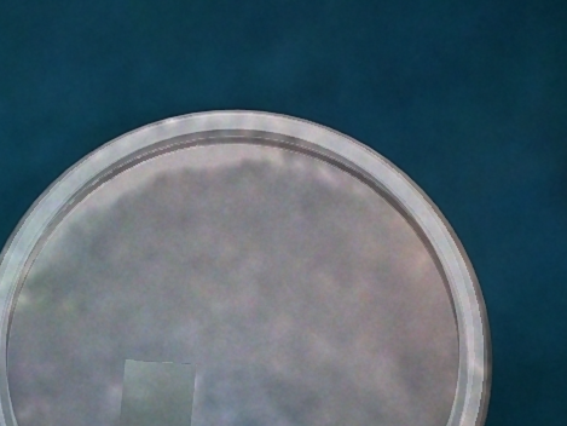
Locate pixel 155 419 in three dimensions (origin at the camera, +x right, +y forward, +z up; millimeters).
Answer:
(-21, 136, -34)

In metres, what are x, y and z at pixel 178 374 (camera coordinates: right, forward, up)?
(-0.017, 0.136, -0.027)

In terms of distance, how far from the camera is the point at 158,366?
136 mm

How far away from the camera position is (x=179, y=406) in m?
0.136

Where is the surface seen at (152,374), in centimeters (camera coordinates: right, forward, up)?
(-2.2, 13.6, -2.7)

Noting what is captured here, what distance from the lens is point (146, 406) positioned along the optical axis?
136mm

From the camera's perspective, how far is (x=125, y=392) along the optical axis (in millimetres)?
136

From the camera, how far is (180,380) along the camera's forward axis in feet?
0.446

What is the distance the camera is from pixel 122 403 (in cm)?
13.6

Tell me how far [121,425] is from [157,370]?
0.011 meters

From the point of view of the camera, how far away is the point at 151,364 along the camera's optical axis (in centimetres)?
13.5

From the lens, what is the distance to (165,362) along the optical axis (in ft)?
0.445

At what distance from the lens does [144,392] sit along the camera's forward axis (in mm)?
136
